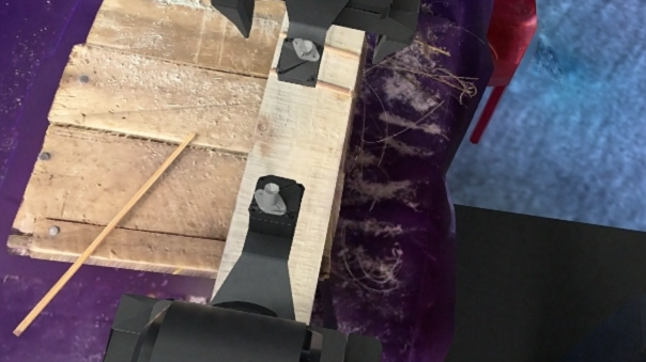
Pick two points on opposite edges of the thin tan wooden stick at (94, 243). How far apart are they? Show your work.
True size ≈ 18.8 cm
Opposite edges: (15, 334), (194, 131)
Apparent size = √((194 − 15)² + (334 − 131)²) = 271 px
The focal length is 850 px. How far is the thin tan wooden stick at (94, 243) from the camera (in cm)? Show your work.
Distance from the camera = focal length × true size / apparent size = 850 × 18.8 / 271 = 59.0 cm
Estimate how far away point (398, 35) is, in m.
0.60
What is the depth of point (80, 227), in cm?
61.5
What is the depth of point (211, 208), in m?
0.64
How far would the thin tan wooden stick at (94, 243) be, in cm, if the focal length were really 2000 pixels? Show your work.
Distance from the camera = focal length × true size / apparent size = 2000 × 18.8 / 271 = 138.7 cm
